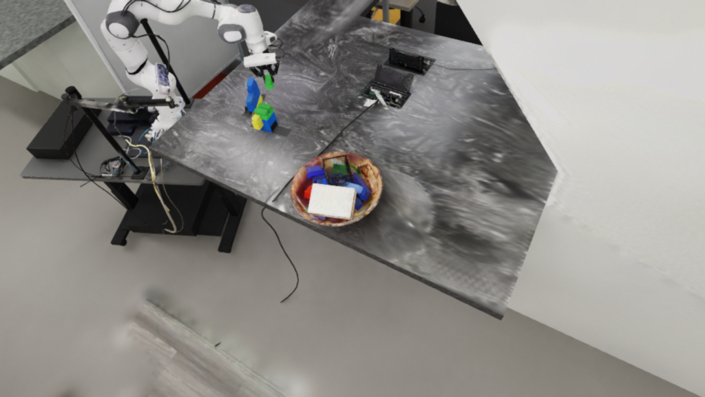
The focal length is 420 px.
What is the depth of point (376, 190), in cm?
158.6
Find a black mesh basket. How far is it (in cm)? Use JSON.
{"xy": [348, 166], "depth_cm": 164.2}
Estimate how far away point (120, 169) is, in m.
2.09
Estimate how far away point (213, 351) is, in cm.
233.0
